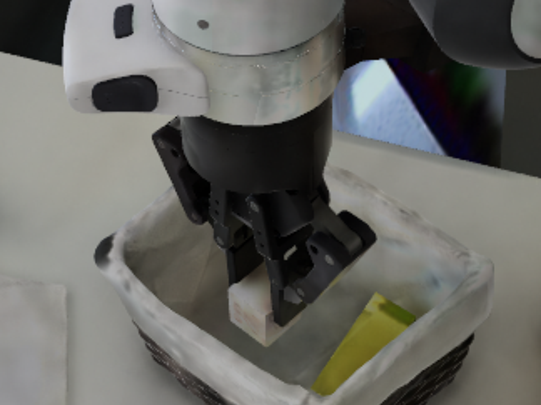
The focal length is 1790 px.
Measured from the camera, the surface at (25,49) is 5.3 feet away.
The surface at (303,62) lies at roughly 2.6 feet from the camera.
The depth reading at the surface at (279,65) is 2.6 feet.
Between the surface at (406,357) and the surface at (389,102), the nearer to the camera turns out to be the surface at (406,357).
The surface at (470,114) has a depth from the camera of 5.9 feet.
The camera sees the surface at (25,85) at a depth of 4.0 feet.
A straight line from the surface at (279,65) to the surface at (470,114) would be 3.4 feet long.
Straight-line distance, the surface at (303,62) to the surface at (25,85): 1.5 feet.
